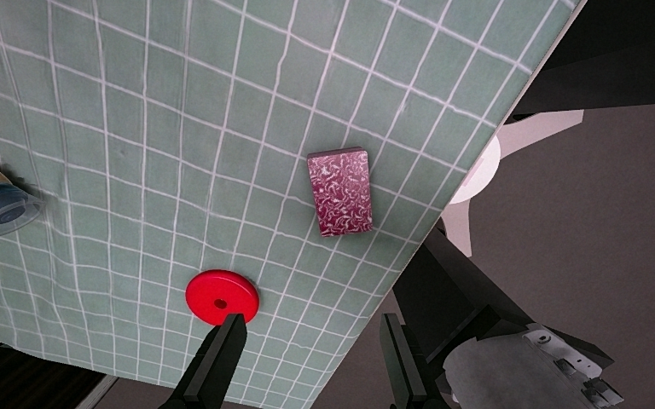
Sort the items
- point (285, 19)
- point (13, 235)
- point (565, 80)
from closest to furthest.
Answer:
point (285, 19), point (13, 235), point (565, 80)

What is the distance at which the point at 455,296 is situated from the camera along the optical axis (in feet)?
1.03

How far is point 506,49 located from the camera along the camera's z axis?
0.545 feet

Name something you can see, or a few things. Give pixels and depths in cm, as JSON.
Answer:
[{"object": "red round disc", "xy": [208, 282], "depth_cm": 24.9}]

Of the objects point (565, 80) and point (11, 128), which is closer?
point (11, 128)

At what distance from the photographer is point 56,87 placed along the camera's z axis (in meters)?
0.18

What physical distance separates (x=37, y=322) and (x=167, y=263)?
27.2cm

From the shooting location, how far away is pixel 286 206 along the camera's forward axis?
0.23 m

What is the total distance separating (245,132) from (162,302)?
11.15 inches

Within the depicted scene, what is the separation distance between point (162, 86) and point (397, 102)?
0.22m

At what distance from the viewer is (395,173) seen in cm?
20.8

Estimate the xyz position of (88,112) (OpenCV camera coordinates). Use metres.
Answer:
(-0.235, -0.091, 0.191)

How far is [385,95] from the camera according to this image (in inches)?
7.20

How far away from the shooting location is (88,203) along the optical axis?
0.742 feet

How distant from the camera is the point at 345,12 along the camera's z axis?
161 millimetres

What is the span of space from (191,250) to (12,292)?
0.30m

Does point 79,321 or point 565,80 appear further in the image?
point 565,80

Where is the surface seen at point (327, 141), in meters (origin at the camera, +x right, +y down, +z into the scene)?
(0.000, -0.065, 0.198)
